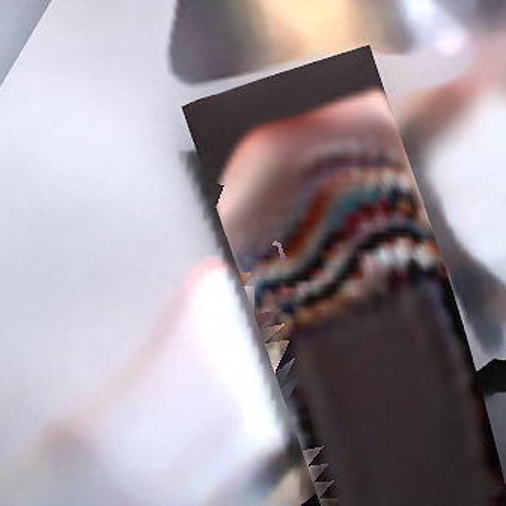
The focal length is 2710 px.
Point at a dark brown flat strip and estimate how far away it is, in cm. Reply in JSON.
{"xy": [341, 211], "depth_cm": 50.2}
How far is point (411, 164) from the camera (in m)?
0.515
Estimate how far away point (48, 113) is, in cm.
52.2
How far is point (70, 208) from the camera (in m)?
0.513
